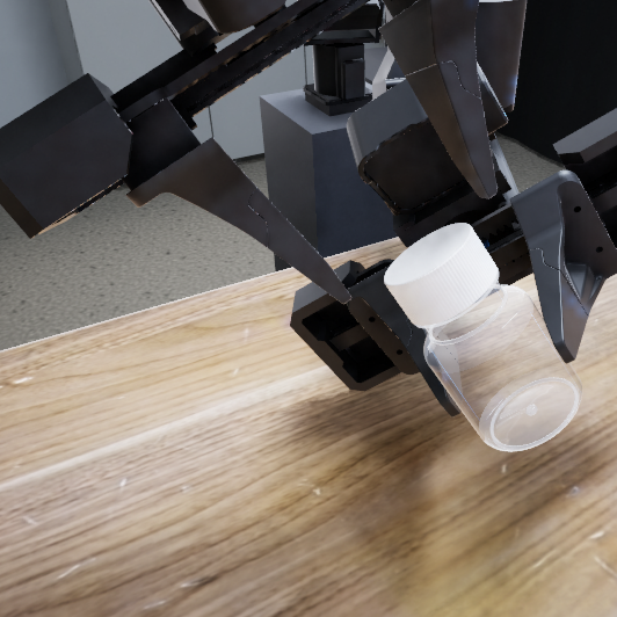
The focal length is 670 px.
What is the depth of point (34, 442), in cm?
34.1
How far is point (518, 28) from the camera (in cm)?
34.4
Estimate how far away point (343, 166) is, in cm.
74.6
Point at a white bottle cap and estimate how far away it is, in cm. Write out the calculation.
Pixel: (425, 271)
Edges: (398, 303), (483, 247)
Apparent span = √((483 − 398)² + (303 − 247)²) = 102 px
Actual span ≈ 3.6 cm
Distance = focal length × actual span / apparent span = 670 × 3.6 / 102 = 23.6 cm
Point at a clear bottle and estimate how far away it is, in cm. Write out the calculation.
Pixel: (501, 351)
Edges: (454, 401), (550, 336)
Apparent span = √((550 − 454)² + (401 − 336)²) = 116 px
Actual span ≈ 4.3 cm
Distance = focal length × actual span / apparent span = 670 × 4.3 / 116 = 24.8 cm
